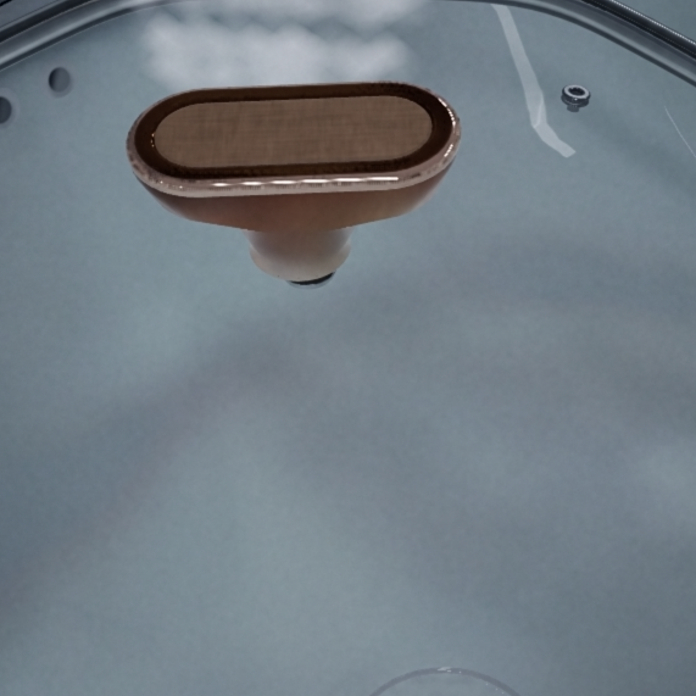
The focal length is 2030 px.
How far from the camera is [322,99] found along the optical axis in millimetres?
464

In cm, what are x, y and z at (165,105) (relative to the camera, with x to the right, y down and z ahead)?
(-4.2, -5.5, 46.6)

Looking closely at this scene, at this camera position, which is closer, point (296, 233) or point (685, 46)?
point (296, 233)

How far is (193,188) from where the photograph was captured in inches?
17.59

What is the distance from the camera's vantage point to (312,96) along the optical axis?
1.526ft

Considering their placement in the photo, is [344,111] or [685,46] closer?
[344,111]

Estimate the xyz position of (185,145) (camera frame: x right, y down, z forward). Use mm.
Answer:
(-36, -45, 455)

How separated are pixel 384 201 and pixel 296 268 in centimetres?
3.3

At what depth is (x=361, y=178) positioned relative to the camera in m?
0.445

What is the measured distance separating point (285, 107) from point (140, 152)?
35 mm

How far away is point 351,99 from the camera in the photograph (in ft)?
1.521

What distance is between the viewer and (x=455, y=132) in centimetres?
45.4

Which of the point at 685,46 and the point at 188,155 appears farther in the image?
the point at 685,46

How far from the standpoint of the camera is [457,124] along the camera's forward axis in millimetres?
456

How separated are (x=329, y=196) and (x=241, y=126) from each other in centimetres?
2.8

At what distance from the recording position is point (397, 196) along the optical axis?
0.449 m

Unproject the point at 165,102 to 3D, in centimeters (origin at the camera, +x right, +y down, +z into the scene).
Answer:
(-4.2, -5.6, 46.6)

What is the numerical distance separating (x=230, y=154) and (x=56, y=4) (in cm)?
15.9

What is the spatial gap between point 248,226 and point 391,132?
0.127ft

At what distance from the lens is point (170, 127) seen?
460 mm

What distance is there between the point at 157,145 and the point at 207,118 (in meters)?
0.014
